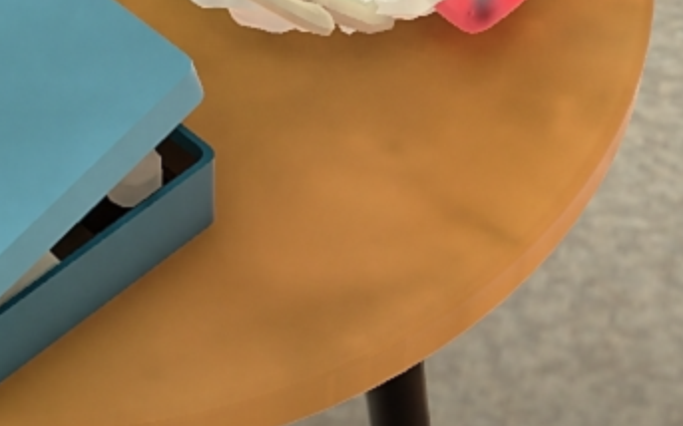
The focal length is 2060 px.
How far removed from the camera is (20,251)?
41.1cm

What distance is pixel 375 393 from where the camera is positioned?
695 millimetres

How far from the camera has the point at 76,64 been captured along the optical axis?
42.5 cm

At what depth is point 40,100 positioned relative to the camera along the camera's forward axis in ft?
1.383

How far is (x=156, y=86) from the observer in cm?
41.9

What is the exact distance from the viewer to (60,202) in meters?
0.411

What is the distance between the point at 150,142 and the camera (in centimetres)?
42.4

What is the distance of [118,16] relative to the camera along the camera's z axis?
42.9cm

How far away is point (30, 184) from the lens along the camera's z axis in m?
0.412
